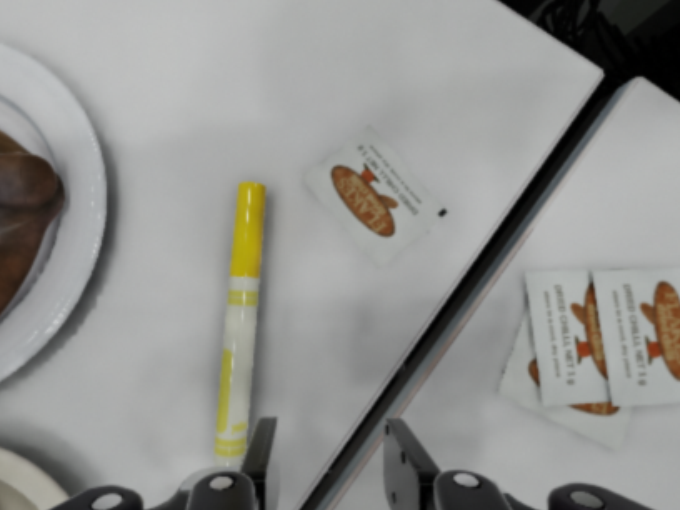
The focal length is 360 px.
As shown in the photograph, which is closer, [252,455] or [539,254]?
[252,455]

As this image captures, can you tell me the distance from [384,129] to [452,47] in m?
0.061

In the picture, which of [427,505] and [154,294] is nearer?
[427,505]

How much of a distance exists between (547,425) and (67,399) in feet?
0.763

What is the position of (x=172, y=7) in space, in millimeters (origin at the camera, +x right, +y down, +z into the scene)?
(-95, -139, 187)

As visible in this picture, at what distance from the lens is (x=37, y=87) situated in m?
0.165

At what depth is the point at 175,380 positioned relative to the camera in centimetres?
17.2

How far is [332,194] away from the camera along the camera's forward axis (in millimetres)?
186

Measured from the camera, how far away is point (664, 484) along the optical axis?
193mm

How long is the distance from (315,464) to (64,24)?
0.267m

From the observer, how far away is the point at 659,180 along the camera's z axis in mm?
206

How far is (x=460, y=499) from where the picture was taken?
0.221ft

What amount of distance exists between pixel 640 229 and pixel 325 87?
0.180m

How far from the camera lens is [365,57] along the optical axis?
196mm

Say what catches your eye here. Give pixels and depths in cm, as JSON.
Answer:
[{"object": "yellow writing implement", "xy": [230, 392], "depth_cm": 16.1}, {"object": "small packet", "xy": [662, 332], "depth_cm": 19.1}, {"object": "sachet", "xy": [559, 295], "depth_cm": 19.0}]

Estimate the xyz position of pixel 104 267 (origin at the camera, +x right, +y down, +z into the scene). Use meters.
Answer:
(-0.121, 0.005, 0.173)

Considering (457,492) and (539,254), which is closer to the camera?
(457,492)

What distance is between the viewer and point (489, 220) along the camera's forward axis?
0.195 meters
